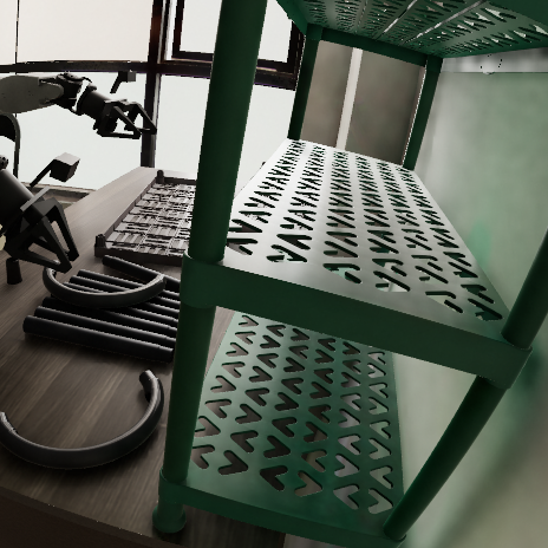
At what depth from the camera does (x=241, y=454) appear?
0.361 meters

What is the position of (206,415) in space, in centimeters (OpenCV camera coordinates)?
(-6.0, 12.6, 39.4)

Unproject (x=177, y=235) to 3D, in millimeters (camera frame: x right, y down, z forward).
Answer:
(-196, -81, 932)

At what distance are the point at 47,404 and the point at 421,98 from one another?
653mm

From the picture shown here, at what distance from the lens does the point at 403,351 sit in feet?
0.796

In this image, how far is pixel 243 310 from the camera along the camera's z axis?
0.247m

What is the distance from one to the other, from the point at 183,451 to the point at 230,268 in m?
0.149

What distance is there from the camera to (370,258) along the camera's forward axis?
30.0cm

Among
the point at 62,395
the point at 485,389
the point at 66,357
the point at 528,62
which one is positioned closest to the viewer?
the point at 485,389

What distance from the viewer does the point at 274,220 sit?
0.329 m

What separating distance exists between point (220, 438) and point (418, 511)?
0.176 metres

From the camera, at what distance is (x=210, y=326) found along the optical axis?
26.2 cm

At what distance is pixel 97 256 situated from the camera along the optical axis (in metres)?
0.793

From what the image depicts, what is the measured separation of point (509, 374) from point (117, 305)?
1.664ft

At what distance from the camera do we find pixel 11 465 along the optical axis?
1.197 feet

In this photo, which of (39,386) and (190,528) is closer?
(190,528)

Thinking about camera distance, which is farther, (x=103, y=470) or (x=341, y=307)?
(x=103, y=470)
